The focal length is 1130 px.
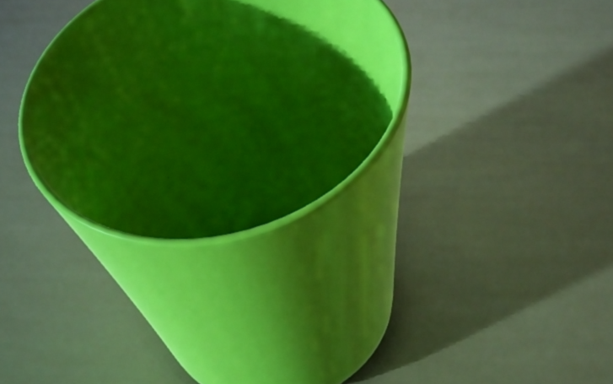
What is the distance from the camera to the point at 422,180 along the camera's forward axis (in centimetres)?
30.5

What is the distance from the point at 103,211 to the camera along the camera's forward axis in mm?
247

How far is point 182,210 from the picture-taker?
0.917 ft

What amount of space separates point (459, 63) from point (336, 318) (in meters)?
0.12

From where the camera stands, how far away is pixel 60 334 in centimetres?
29.1

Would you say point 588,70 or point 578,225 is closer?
point 578,225

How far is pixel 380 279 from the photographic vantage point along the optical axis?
243 mm

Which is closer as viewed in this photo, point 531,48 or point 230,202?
point 230,202

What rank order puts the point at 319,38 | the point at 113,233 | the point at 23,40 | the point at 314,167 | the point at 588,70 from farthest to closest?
the point at 23,40, the point at 588,70, the point at 314,167, the point at 319,38, the point at 113,233

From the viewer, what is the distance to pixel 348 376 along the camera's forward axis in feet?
0.86

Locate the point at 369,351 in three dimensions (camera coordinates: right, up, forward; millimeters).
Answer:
(15, -37, 262)

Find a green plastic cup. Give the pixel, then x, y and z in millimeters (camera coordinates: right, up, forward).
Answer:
(263, 158), at (-11, 8, 280)

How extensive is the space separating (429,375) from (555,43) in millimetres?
115

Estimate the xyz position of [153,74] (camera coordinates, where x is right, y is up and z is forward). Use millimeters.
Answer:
(-35, 26, 254)

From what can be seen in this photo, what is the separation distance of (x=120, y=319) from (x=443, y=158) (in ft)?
0.32

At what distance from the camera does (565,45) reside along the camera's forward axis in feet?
1.08

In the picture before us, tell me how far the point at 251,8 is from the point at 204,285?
0.07 metres

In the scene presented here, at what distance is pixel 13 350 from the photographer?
290 millimetres
